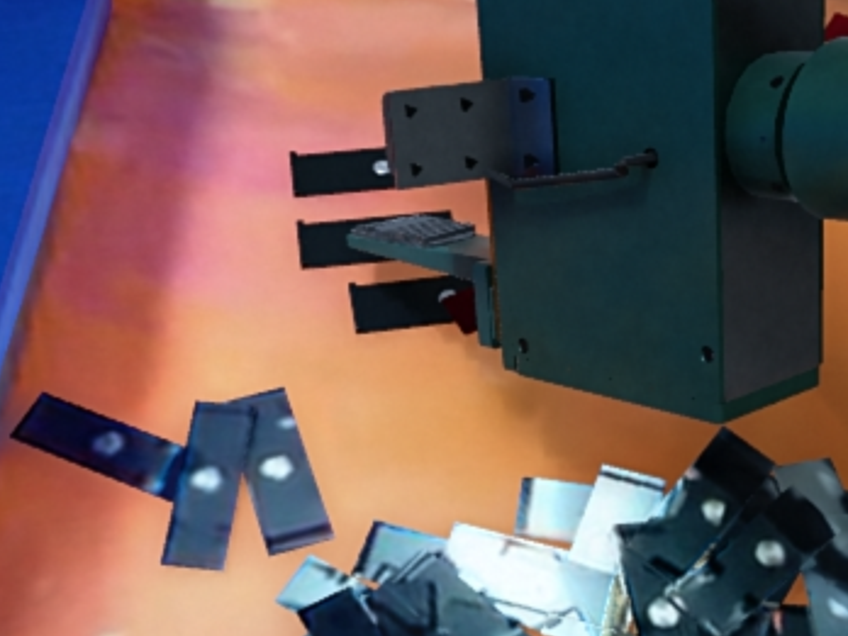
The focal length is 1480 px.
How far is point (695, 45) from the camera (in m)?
0.361
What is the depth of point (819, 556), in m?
0.462
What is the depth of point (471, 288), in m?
0.529
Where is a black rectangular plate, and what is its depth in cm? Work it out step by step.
Pixel: (795, 522)
Edges: (731, 536), (777, 587)
Apparent size = sqrt((777 - 731)**2 + (587 - 536)**2) = 69 px
Real size ~ 2.1 cm
Distance from the camera = focal length * real size / apparent size = 1480 * 2.1 / 69 = 45.0 cm
